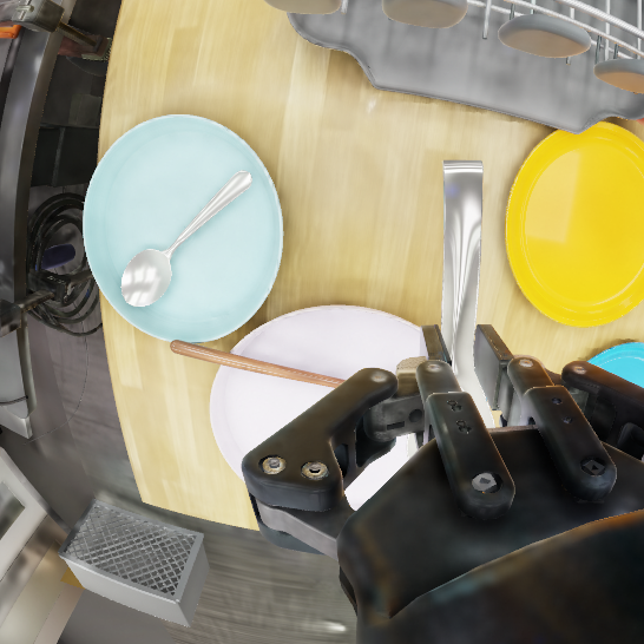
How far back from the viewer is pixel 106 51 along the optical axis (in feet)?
0.858

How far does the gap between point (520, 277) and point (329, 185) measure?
167 mm

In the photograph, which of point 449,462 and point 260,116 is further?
point 260,116

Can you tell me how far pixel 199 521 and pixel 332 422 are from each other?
69.21 inches

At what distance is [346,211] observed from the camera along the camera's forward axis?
0.287m

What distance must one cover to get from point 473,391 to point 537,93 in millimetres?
218

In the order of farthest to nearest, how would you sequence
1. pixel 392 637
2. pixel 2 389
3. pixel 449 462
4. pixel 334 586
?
pixel 334 586 → pixel 2 389 → pixel 449 462 → pixel 392 637

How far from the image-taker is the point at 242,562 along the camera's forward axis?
161.7cm

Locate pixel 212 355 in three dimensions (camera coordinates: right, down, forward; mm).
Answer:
(-89, 28, 309)

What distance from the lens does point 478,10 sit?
0.196 meters

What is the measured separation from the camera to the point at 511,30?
0.129 m

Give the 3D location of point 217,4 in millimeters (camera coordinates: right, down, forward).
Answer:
(-95, -252, 233)

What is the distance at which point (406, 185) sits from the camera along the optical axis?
0.900 feet

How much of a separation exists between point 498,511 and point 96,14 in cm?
146.9

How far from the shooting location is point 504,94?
22.0 centimetres

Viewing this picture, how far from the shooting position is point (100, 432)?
140.0cm

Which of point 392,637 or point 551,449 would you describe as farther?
point 551,449
